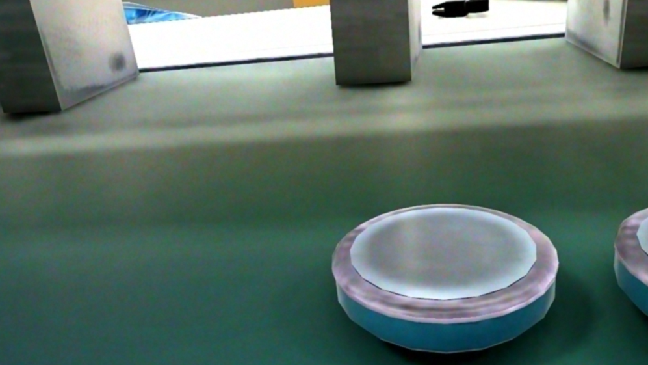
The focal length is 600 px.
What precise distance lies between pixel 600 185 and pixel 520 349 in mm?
100

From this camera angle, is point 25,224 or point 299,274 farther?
point 25,224

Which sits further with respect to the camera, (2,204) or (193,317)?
(2,204)

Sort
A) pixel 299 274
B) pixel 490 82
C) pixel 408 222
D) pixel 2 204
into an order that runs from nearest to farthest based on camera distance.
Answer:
pixel 408 222, pixel 299 274, pixel 2 204, pixel 490 82

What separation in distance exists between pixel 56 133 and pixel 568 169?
0.960ft

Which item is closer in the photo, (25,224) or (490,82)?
(25,224)

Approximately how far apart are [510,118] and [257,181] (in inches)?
5.17

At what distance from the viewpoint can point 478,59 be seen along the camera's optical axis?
16.73 inches

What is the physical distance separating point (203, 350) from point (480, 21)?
494 millimetres

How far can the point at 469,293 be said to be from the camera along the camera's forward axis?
0.418 feet

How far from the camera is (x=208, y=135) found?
0.329 m

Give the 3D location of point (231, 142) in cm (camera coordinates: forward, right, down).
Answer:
(31.2, -4.9, -2.1)

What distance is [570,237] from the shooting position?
185 millimetres

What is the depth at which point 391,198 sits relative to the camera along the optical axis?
226 millimetres

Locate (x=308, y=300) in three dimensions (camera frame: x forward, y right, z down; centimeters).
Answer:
(16.9, -0.4, 3.3)

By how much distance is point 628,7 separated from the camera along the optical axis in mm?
341

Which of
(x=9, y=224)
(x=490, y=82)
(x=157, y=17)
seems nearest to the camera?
(x=9, y=224)

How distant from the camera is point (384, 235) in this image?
15.5cm

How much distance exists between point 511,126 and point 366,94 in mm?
110

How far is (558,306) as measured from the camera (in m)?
0.154

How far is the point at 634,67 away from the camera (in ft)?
1.173

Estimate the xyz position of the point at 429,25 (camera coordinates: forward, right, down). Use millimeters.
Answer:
(578, 102, -151)

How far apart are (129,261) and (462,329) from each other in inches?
4.85
